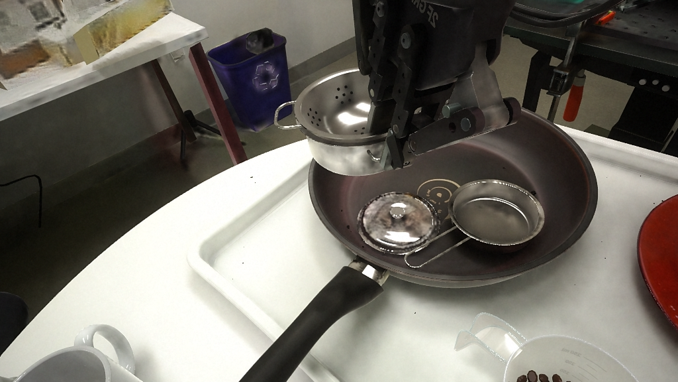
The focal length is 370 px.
So how far is the small steel pan seen at 494,204 from the domed lid seen at 399,233, in inches? Number only.
=> 4.9
From the camera, how far is the small steel pan seen at 494,204, in inches? Number only.
=> 17.3
The domed lid seen at 399,233 — depth, in inches? Number only.
=> 16.2
The spot at pixel 571,11 is how far from the colander seen at 324,108, in inches? Number only.
=> 20.8
